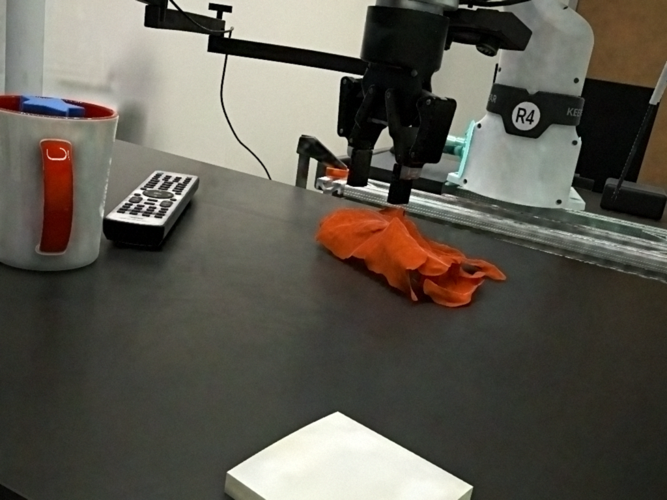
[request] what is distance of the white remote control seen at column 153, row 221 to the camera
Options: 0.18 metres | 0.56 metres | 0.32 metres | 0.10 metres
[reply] 0.56 metres
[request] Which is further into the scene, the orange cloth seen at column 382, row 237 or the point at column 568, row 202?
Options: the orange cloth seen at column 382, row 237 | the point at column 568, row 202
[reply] the point at column 568, row 202
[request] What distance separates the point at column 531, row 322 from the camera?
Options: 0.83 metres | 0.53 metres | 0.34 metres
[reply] 0.53 metres
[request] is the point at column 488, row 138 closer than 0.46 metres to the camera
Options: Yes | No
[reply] No
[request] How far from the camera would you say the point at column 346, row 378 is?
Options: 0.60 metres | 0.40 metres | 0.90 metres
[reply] 0.40 metres
